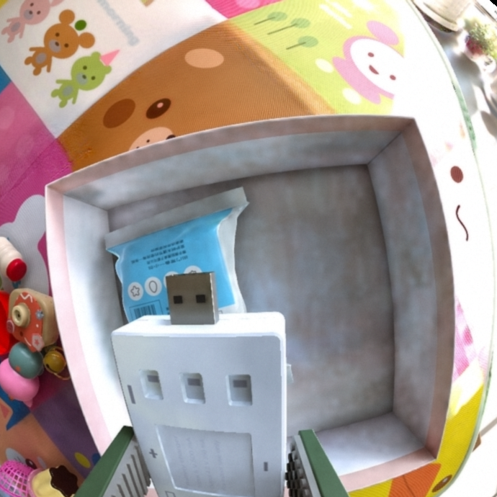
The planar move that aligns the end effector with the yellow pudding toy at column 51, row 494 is 7 in left and 7 in down.
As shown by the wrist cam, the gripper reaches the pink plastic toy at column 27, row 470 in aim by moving down.
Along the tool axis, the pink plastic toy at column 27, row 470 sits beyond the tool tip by 4 in.
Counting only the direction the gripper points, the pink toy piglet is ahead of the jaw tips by 3 in.
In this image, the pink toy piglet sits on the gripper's left.
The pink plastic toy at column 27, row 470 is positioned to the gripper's left.
